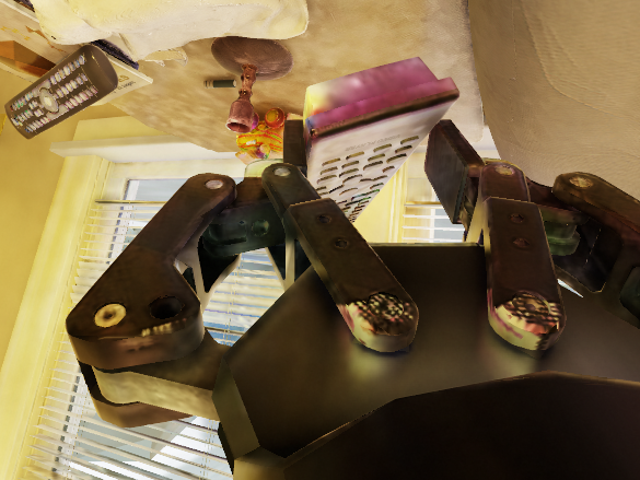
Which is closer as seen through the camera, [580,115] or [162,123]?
[580,115]

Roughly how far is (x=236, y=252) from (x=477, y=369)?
0.07 metres

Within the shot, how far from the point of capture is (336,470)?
0.05 meters

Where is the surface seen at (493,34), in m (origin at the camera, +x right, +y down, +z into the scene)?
(0.096, -0.116, 0.251)

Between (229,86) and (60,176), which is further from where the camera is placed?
(60,176)

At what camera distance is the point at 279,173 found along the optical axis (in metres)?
0.12

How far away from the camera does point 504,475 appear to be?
0.141ft

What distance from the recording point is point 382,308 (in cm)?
8.2

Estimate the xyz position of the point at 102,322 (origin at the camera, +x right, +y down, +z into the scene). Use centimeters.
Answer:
(-3.9, 1.4, 8.1)

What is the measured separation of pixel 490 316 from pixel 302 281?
1.43 inches

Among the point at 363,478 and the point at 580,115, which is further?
the point at 580,115

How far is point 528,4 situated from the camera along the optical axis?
205 mm

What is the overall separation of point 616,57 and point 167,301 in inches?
8.84

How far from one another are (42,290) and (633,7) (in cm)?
116.5

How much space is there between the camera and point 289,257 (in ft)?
0.37

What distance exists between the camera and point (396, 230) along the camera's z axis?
0.80 meters

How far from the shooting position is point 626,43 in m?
0.20
